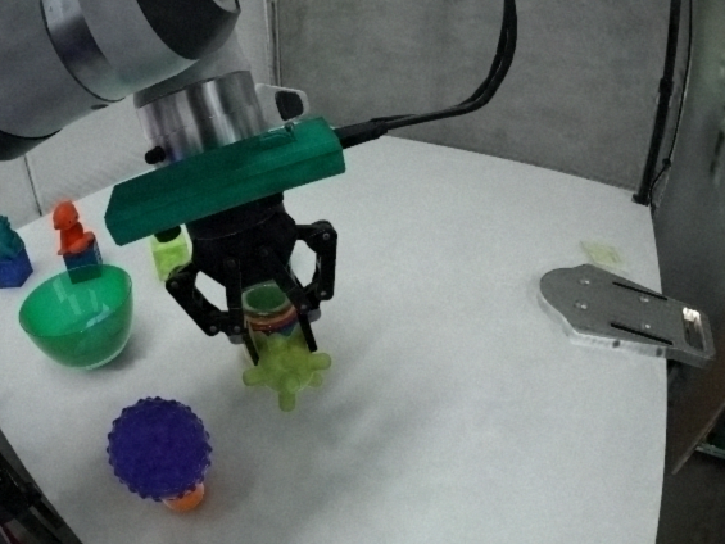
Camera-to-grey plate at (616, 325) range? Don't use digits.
Five hundred twenty-one millimetres.

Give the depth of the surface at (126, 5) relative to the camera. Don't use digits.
One hundred thirty-nine millimetres.

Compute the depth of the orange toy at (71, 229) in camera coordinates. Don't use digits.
Five hundred eighty-nine millimetres.

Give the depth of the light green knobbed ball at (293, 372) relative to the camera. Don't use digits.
Three hundred thirty-eight millimetres.

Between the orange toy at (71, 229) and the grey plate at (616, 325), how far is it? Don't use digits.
Eight hundred eleven millimetres.

